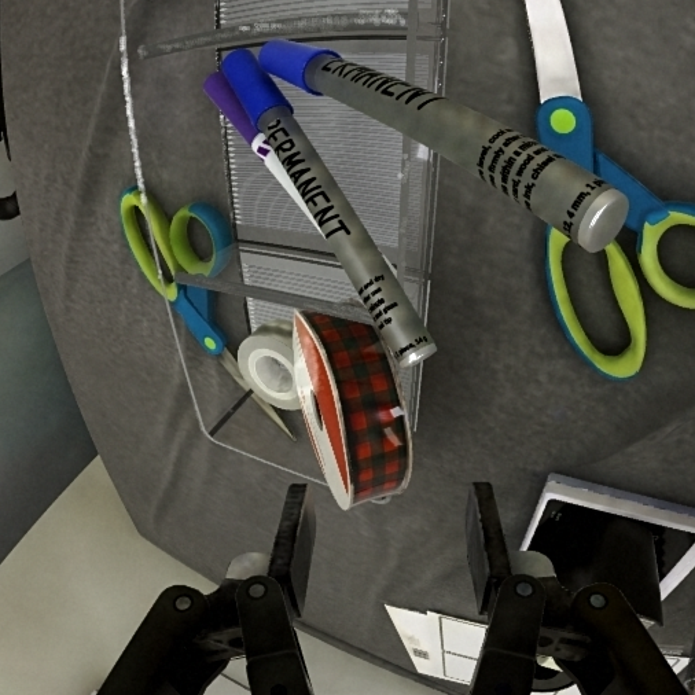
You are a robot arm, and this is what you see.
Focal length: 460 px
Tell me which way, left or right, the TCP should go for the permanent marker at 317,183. left
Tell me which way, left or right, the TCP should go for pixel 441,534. right
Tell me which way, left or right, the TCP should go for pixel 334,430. left
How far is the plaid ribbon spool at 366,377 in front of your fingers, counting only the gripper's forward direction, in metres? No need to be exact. 0.04 m
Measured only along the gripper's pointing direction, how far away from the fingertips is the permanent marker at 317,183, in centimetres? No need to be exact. 6 cm
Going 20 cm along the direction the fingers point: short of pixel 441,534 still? no
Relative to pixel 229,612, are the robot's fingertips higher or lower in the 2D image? higher
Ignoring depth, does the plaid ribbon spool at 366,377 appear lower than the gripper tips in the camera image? no
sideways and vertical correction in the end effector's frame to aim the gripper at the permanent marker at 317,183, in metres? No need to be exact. left: 0.03 m; up: 0.09 m
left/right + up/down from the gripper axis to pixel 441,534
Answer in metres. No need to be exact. right: 0.04 m; down: 0.16 m
